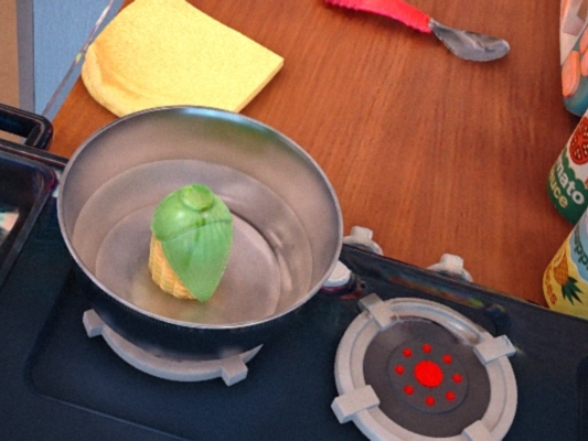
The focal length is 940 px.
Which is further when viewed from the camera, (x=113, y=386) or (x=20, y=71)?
(x=20, y=71)

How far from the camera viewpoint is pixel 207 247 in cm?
38.5

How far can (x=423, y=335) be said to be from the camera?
430 millimetres

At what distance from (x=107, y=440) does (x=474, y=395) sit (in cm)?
16.0

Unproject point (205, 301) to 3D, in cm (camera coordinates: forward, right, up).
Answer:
(41.3, -3.9, -3.6)

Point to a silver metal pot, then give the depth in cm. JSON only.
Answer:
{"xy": [116, 216], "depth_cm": 43.0}

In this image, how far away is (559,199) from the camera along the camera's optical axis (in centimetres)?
55.8

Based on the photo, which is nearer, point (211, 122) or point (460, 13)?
point (211, 122)

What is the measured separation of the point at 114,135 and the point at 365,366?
5.86 inches

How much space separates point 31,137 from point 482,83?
306 millimetres

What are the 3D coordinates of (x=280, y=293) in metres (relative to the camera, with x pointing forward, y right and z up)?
(0.424, -0.006, -0.033)

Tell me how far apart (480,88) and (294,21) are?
131 mm

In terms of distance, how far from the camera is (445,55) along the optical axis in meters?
0.638

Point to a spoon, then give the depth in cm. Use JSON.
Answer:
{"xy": [401, 11], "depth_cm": 63.5}

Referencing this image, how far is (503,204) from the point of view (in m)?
0.560

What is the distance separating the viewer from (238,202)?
0.448 metres

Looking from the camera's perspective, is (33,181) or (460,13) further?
(460,13)

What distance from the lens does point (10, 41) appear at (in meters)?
1.597

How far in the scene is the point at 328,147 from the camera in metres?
0.561
